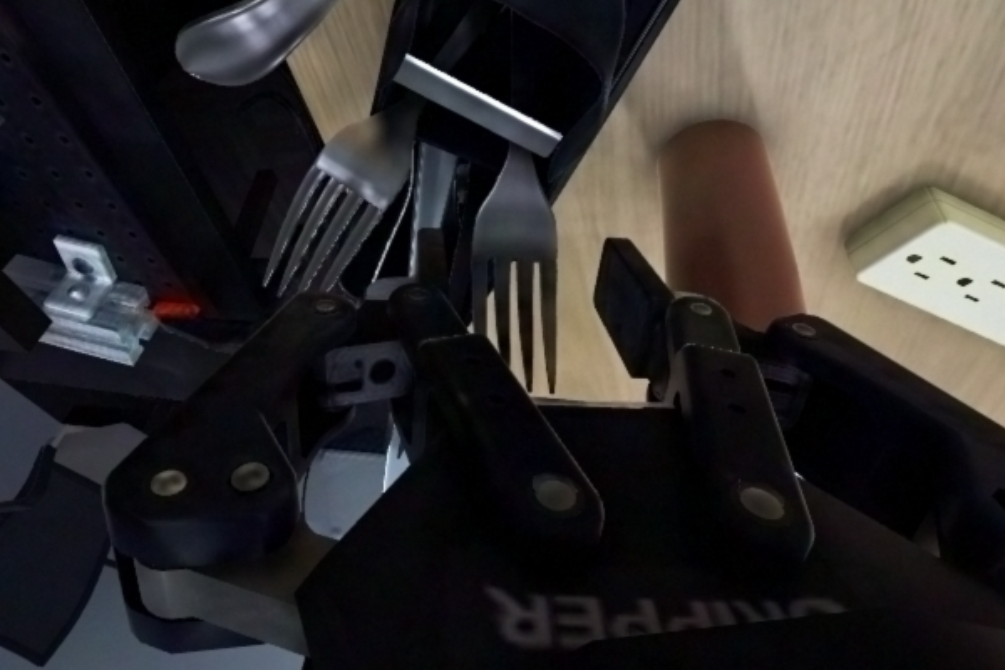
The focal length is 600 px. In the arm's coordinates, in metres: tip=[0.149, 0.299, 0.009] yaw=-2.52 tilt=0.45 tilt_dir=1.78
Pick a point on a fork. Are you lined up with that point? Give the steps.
Fork: pixel (508, 215)
Where the gripper would land: (522, 230)
Error right in the picture ~ -0.005 m
Error up in the picture ~ 0.002 m
Picture right, in the arm's axes = (cos(yaw), sin(yaw)) = (cos(-2.52), sin(-2.52)) = (-0.813, -0.582)
Picture up, in the arm's axes = (-sin(yaw), cos(yaw)) = (0.582, -0.813)
Move = error right * picture right + error up * picture up = -0.005 * (-0.813, -0.582) + 0.002 * (0.582, -0.813) = (0.005, 0.001) m
New position = tip + move = (0.149, 0.299) + (0.005, 0.001) = (0.154, 0.300) m
Distance to move = sqrt(0.005**2 + 0.001**2) = 0.005 m
Lined up (within 0.02 m)? 0.005 < 0.02, so yes
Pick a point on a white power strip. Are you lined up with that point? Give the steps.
White power strip: pixel (893, 258)
Where the gripper would land: (522, 230)
Error right in the picture ~ 0.178 m
Error up in the picture ~ -0.075 m
Picture right, in the arm's axes = (cos(yaw), sin(yaw)) = (cos(-2.52), sin(-2.52)) = (-0.813, -0.582)
Picture up, in the arm's axes = (-sin(yaw), cos(yaw)) = (0.582, -0.813)
Move = error right * picture right + error up * picture up = 0.178 * (-0.813, -0.582) + (-0.075) * (0.582, -0.813) = (-0.188, -0.043) m
New position = tip + move = (0.149, 0.299) + (-0.188, -0.043) = (-0.039, 0.256) m
Distance to move = sqrt((-0.188)**2 + (-0.043)**2) = 0.193 m
Lined up (within 0.02 m)? 0.193 >= 0.02, so no
